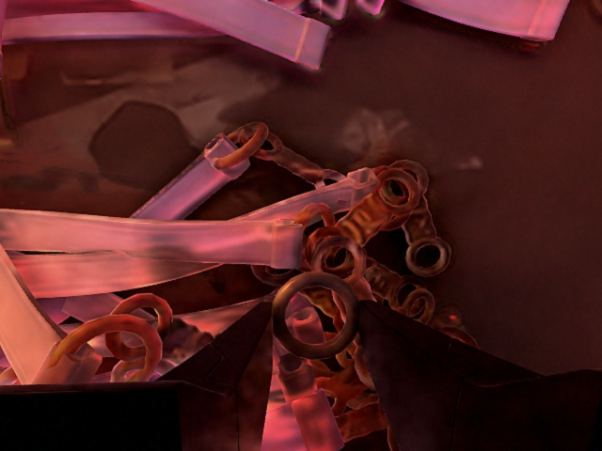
I want to know how far the double-ring connector at [419, 219] is from the camera.
Around 152mm.
What's the z-distance of the point at [52, 259] from the camera?
Roughly 121mm.
Estimate depth: the point at [310, 330].
Close to 133mm.
Estimate the camera's range to the point at [417, 429].
Roughly 70mm.
